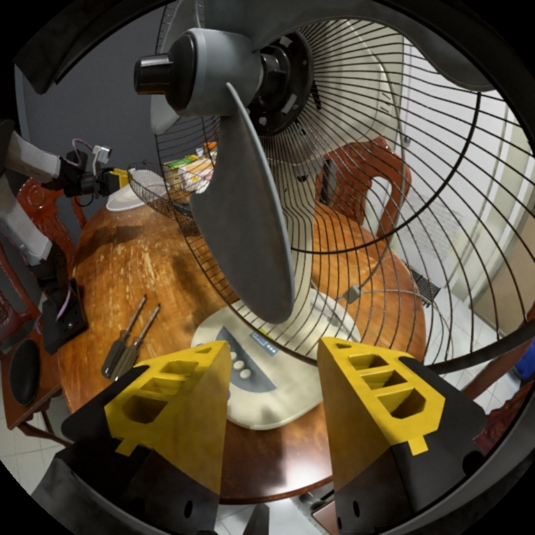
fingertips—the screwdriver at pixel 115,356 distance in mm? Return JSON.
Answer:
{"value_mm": 368}
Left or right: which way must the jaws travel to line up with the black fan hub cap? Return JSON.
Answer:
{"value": "left"}
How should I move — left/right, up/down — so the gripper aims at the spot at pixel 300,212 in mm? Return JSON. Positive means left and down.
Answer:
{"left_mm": -30, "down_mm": -24}
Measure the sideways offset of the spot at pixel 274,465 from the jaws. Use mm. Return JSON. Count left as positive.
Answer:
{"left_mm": -7}
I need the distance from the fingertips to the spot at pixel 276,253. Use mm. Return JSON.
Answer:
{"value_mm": 47}
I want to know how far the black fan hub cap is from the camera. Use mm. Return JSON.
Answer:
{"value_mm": 89}
